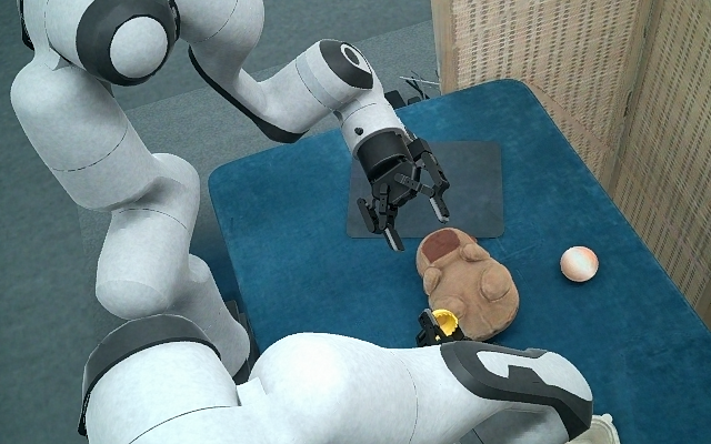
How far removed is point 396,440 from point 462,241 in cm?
74.8

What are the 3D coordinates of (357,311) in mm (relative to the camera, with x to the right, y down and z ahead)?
(3, 156, 1428)

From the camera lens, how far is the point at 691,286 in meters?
1.921

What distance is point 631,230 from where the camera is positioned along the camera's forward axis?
1.474 metres

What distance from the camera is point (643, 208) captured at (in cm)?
208.1

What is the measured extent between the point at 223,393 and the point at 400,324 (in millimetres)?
847

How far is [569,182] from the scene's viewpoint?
155.6 cm

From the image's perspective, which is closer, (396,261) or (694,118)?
(396,261)

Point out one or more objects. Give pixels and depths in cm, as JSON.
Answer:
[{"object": "brown toy capybara", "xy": [486, 295], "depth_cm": 126.6}]

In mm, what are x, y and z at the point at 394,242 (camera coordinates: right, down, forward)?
(58, 30, 1194)

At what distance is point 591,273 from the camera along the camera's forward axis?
4.551ft

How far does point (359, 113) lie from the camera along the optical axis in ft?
4.026

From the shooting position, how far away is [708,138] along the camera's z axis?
5.531 ft

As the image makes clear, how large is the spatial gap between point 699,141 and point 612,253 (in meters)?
0.449

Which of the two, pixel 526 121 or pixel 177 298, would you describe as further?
pixel 526 121

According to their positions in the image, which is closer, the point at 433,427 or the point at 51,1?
the point at 433,427

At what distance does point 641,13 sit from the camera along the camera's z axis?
178.7 cm

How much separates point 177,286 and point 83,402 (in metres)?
0.493
